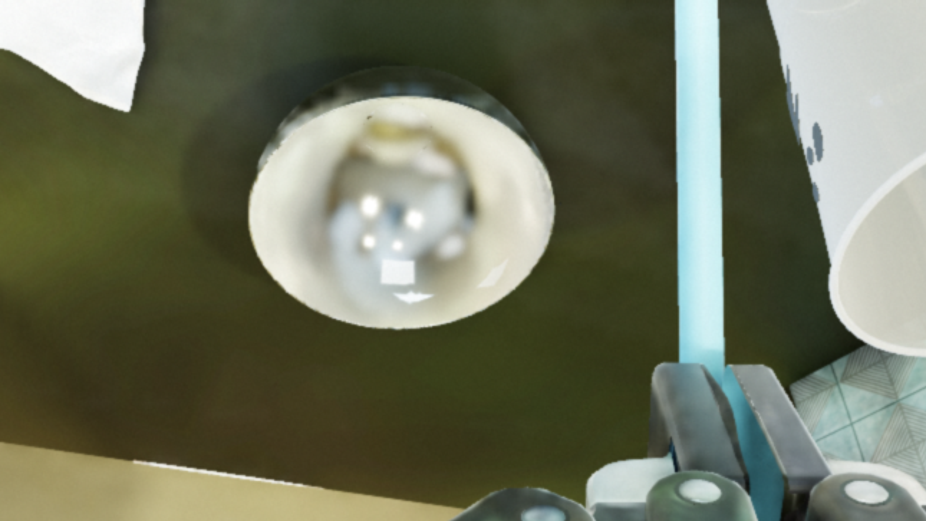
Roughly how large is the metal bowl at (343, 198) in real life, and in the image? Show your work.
Actual span ≈ 12.4 cm
Edge pixels: (250, 197), (554, 197)
Span in the image = 554 - 250 = 304 px
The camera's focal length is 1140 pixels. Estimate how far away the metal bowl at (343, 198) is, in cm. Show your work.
Distance from the camera = focal length × actual span / span in the image = 1140 × 12.4 / 304 = 46.5 cm
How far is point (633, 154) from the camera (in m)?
0.52
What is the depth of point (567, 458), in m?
0.70
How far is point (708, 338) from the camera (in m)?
0.17
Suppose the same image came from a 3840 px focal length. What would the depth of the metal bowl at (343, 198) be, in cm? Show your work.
Distance from the camera = focal length × actual span / span in the image = 3840 × 12.4 / 304 = 156.6 cm
